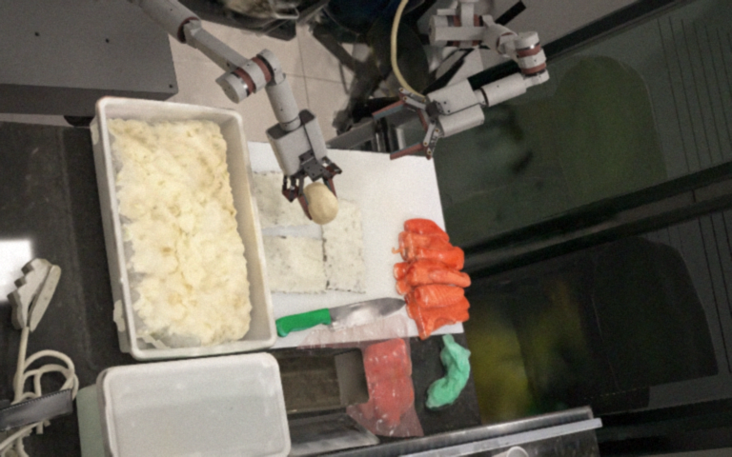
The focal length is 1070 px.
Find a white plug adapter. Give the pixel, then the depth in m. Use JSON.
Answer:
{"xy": [36, 281], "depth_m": 1.635}

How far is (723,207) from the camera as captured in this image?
2.398 m

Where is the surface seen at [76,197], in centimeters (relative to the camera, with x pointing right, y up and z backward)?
(-47.4, 5.1, -175.7)

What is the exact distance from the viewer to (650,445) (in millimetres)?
2509

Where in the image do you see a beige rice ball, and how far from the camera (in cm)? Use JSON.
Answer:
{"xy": [320, 202], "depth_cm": 189.5}

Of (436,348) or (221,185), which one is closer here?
(221,185)

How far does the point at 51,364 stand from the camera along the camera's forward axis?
165.3cm

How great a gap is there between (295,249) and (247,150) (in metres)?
0.223

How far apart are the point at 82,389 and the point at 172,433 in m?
0.158

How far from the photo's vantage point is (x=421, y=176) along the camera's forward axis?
2361 mm

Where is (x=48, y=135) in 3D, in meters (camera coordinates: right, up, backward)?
(-0.519, 0.152, -1.750)

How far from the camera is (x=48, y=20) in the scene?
8.282 ft

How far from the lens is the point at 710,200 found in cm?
242.2

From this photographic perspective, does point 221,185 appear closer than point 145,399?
No

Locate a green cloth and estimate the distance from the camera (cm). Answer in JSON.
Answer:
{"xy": [456, 376], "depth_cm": 221.7}

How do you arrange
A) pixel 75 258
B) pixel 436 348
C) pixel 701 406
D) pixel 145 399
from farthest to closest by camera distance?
pixel 701 406, pixel 436 348, pixel 75 258, pixel 145 399

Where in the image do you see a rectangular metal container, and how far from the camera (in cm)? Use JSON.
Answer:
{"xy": [358, 386], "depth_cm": 200.0}

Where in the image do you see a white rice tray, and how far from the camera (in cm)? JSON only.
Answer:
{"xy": [255, 277], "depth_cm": 190.1}

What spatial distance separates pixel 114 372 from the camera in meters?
1.588

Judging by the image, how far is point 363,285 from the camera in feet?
7.026

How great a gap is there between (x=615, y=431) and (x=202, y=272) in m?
1.240

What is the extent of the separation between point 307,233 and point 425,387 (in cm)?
41.7
